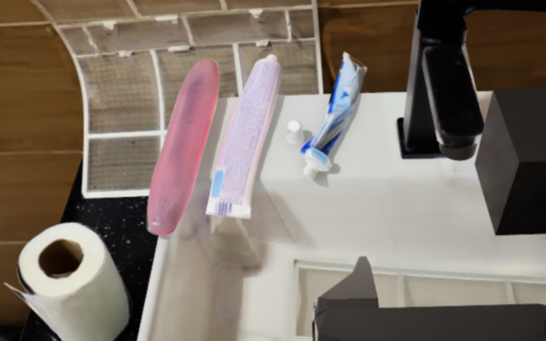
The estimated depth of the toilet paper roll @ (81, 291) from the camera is 49.6 cm.
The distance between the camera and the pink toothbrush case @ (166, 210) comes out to 46.1 cm.
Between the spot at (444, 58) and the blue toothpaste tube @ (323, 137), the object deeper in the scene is the blue toothpaste tube @ (323, 137).
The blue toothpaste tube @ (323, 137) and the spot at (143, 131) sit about 26.7 cm from each other.
